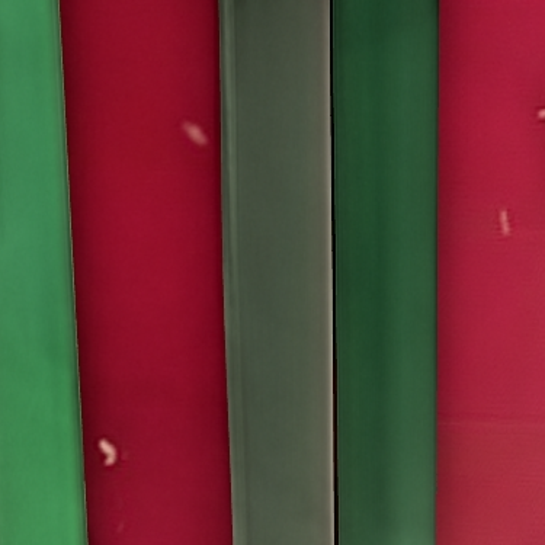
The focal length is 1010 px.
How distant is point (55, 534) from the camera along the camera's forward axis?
18.0cm

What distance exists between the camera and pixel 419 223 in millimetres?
162

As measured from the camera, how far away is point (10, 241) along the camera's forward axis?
0.170 meters

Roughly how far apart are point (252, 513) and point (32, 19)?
0.089m

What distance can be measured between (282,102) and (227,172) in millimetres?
14

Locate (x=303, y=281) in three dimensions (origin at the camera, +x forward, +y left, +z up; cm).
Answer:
(16.6, -0.5, -0.1)

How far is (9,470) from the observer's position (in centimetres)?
17.8

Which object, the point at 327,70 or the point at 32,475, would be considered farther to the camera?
the point at 32,475

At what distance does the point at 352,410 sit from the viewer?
0.170m

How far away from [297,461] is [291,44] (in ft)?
0.227

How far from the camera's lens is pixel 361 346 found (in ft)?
0.551

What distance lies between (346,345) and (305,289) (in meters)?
0.011

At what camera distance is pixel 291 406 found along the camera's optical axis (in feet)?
0.562

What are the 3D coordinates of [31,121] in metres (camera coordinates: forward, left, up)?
(0.165, 0.038, 0.024)

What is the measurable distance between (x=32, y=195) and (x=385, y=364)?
0.063 metres

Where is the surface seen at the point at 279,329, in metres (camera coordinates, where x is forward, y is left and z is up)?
(0.168, -0.001, -0.009)

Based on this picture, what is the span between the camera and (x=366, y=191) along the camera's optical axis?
162 mm

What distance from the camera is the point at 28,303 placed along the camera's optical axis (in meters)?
0.172
